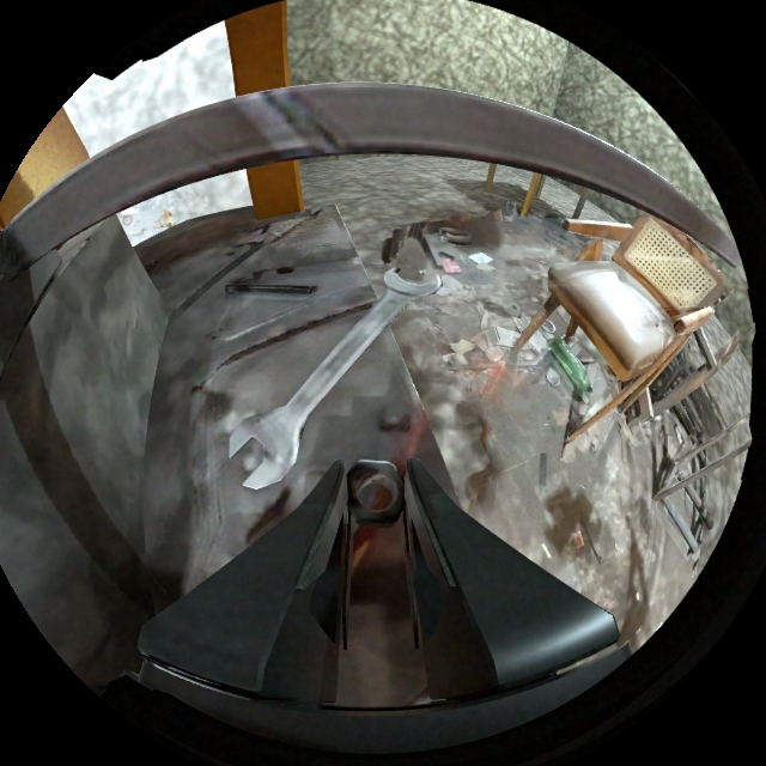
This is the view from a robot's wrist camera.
**my fingertips and the dark metal pin, less than 400 mm apart?**
Yes

**Give the along-axis distance from the fingertip plane to the open-end wrench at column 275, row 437. Measure in mm. Number only.**
36

**Check whether the open-end wrench lies right of the TCP.**
No

